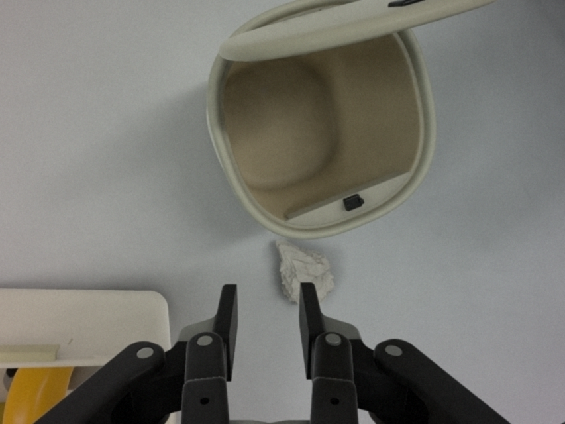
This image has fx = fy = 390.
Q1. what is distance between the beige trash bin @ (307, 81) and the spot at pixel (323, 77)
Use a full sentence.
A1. Measured in 3D, the distance from the beige trash bin @ (307, 81) to the spot at pixel (323, 77) is 15 millimeters.

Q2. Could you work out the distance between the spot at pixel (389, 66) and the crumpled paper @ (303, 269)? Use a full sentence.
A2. The vector from the spot at pixel (389, 66) to the crumpled paper @ (303, 269) has a length of 184 millimeters.

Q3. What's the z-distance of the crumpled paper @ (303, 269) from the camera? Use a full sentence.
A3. Relative to the camera, the crumpled paper @ (303, 269) sits at a depth of 355 millimeters.

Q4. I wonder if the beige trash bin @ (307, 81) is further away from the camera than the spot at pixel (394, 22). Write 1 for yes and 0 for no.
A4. 1

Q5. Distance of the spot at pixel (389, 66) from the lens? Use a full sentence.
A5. The spot at pixel (389, 66) is at a depth of 254 millimeters.

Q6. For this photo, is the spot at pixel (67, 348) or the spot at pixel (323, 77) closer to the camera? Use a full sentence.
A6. Of the spot at pixel (67, 348) and the spot at pixel (323, 77), the shallower in depth is the spot at pixel (67, 348).

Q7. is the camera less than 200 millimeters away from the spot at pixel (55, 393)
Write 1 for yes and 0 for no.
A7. 0

